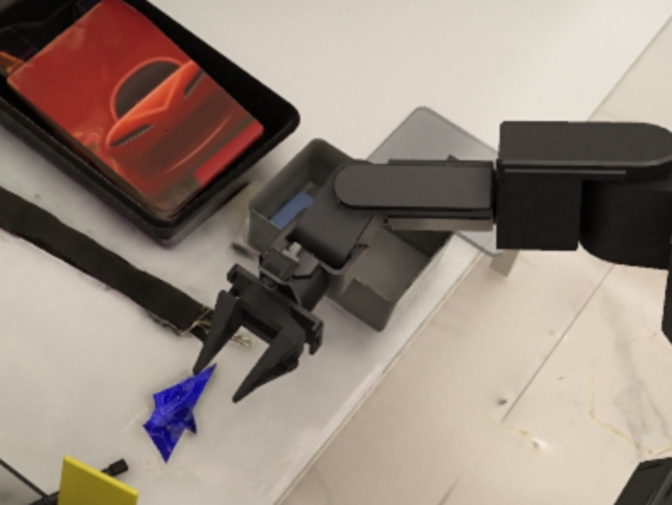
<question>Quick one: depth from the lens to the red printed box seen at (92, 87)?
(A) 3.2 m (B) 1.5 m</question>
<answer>(B) 1.5 m</answer>
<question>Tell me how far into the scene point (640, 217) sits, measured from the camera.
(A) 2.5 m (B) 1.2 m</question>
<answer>(B) 1.2 m</answer>
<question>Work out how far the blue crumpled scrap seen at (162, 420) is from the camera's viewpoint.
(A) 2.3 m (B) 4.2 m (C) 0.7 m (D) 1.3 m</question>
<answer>(D) 1.3 m</answer>
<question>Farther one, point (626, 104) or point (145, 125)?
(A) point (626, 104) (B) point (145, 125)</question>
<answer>(A) point (626, 104)</answer>
